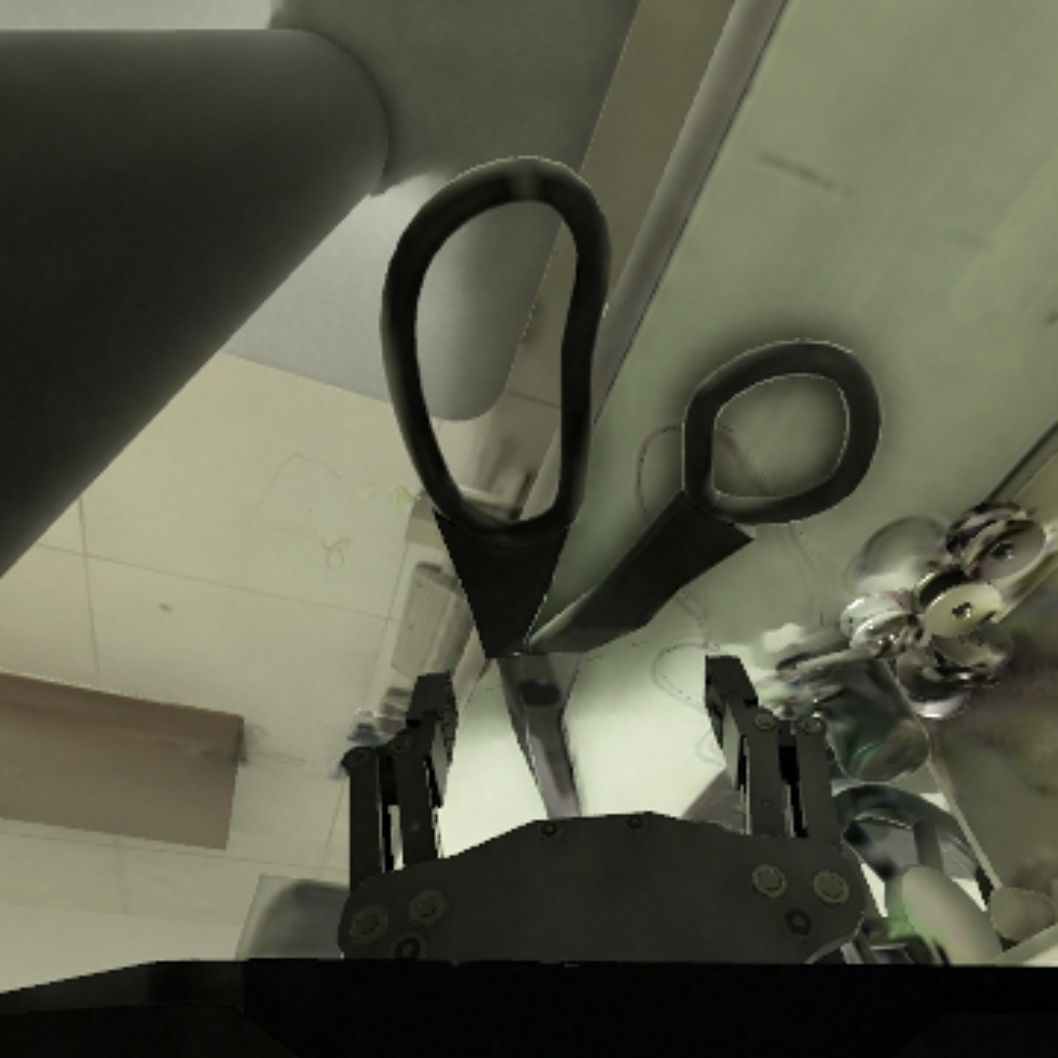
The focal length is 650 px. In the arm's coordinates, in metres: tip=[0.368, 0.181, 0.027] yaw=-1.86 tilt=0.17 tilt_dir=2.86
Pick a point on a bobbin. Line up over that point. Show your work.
Bobbin: pixel (894, 639)
Going straight down, the gripper lands at: (576, 653)
Gap right in the image ≈ 0.092 m
Gap up in the image ≈ -0.001 m
Image right, in the arm's axes = (cos(yaw), sin(yaw)) = (cos(-1.86), sin(-1.86)) = (-0.285, -0.958)
Image up, in the arm's axes = (-sin(yaw), cos(yaw)) = (0.958, -0.285)
Move = gap right · image right + gap up · image up = 0.092 · (-0.285, -0.958) + (-0.001) · (0.958, -0.285) = (-0.027, -0.088) m
Goal = tip + move = (0.368, 0.181) + (-0.027, -0.088) = (0.341, 0.093) m
Length of the move = √((-0.027)² + (-0.088)²) = 0.092 m
Lined up before moving (within 0.02 m)? 0.092 ≥ 0.02, so no
